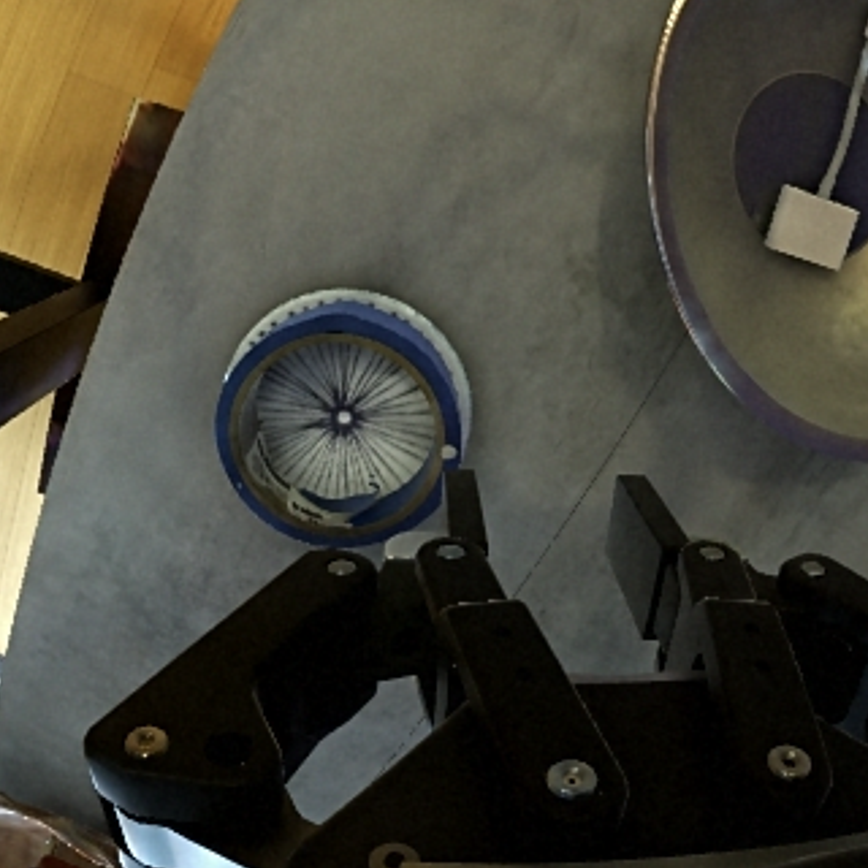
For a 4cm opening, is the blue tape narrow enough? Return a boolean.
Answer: False
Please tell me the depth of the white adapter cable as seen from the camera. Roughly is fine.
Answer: The distance from the camera to the white adapter cable is 25cm.
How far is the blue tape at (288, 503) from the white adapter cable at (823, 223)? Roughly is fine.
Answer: The distance separating the blue tape at (288, 503) and the white adapter cable at (823, 223) is roughly 24cm.
